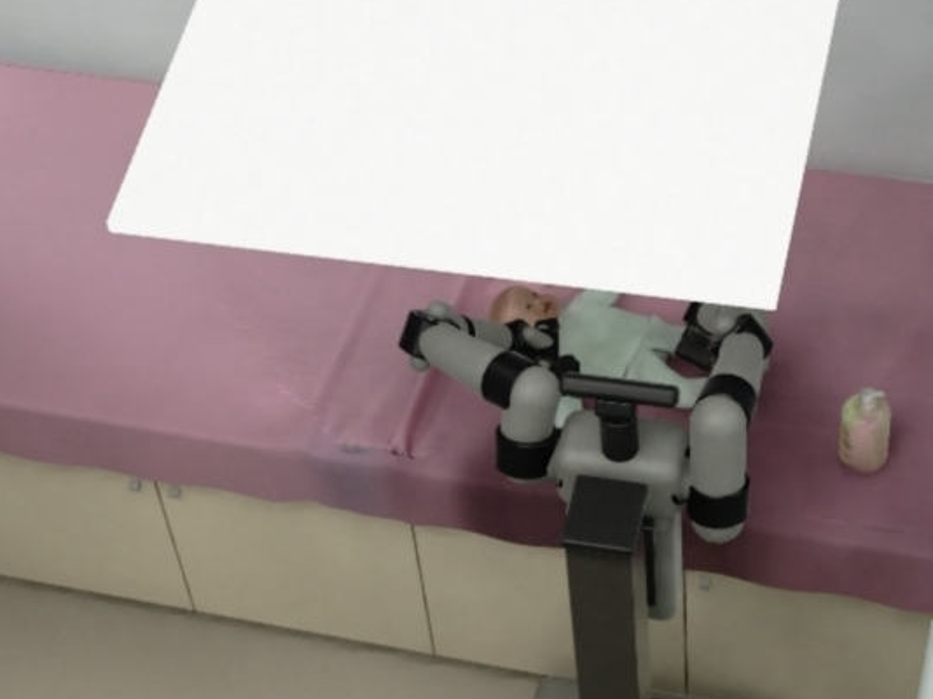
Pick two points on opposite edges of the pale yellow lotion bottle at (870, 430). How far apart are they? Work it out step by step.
True span ~ 8.1 cm
Edge pixels: (840, 427), (888, 432)
Span in pixels = sqrt((888 - 840)**2 + (432 - 427)**2) = 48 px
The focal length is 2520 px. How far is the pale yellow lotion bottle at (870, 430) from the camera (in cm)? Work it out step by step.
Depth = focal length * true span / span in pixels = 2520 * 8.1 / 48 = 425.2 cm
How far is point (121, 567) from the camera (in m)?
5.059
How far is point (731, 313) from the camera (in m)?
3.983
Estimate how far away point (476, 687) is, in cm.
503.9
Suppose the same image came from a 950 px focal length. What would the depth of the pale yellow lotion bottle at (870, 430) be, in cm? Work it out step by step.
Depth = focal length * true span / span in pixels = 950 * 8.1 / 48 = 160.3 cm
